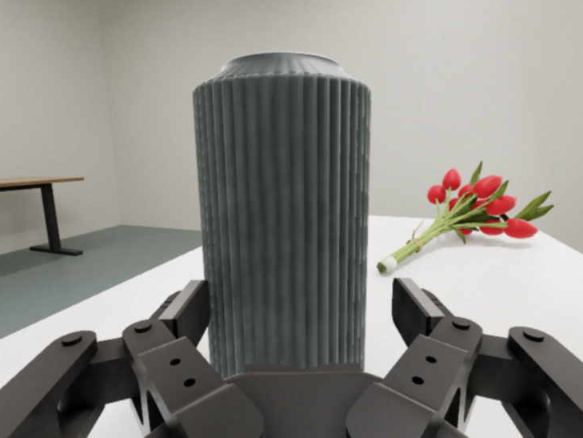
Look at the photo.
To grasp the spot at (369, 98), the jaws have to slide right.
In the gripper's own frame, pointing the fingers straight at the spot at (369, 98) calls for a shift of 3 centimeters right and 9 centimeters up.
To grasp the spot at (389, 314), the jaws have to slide right.
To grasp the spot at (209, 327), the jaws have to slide left.
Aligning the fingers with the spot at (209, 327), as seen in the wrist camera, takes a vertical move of 3 centimeters down.
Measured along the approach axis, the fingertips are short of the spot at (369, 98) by 2 centimeters.
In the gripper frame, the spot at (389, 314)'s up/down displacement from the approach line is 9 centimeters down.
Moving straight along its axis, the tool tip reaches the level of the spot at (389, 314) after 14 centimeters.
